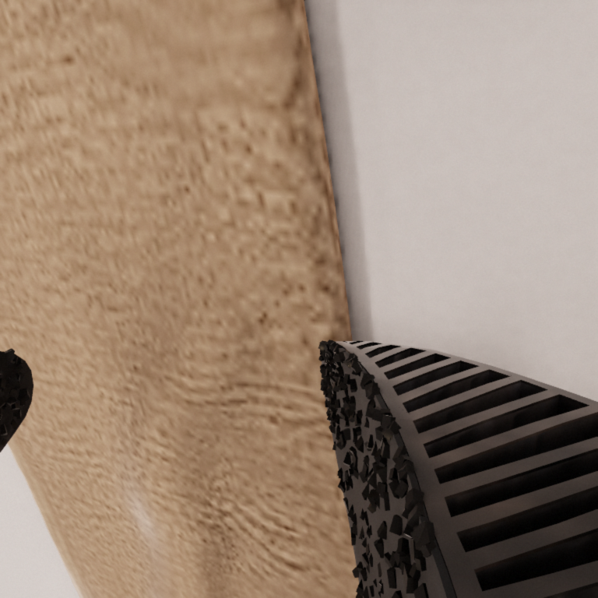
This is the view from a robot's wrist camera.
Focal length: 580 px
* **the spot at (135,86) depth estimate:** 11.8 cm
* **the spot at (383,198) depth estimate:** 10.9 cm
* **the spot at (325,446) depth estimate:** 14.2 cm
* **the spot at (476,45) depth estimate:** 8.9 cm
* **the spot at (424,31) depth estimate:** 9.2 cm
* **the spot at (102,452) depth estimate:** 20.1 cm
